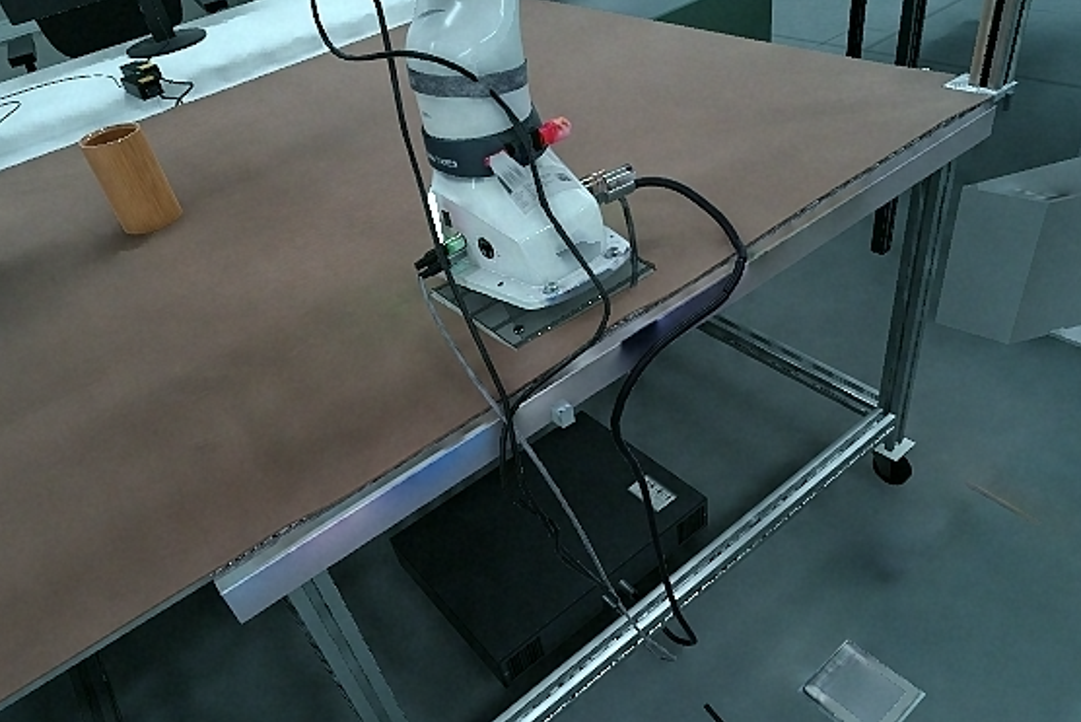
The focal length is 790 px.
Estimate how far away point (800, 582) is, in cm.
137.2
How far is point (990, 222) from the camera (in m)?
1.626
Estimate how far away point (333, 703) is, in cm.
133.3
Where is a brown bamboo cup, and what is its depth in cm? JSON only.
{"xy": [113, 156], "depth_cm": 102.9}
